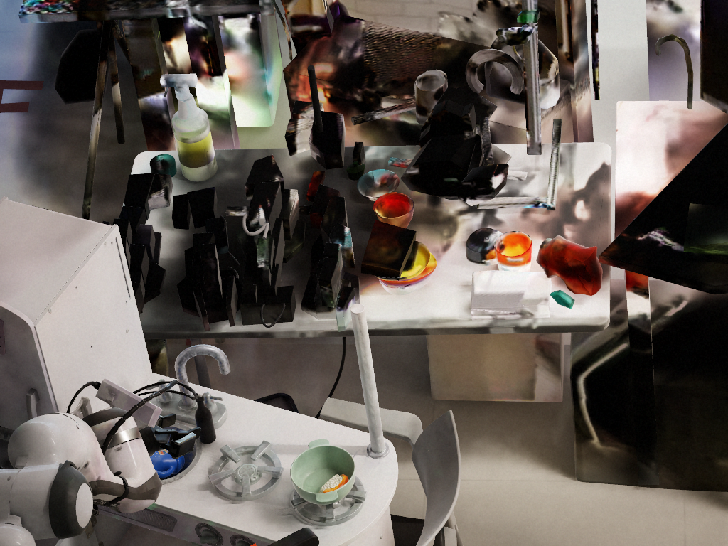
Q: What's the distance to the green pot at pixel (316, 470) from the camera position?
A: About 4.03 meters
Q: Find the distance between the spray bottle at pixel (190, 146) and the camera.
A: About 5.09 meters
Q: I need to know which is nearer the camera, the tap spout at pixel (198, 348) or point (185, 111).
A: The tap spout at pixel (198, 348)
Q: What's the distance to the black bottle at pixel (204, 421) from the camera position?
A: About 4.12 meters
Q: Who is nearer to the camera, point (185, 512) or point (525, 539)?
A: Point (185, 512)
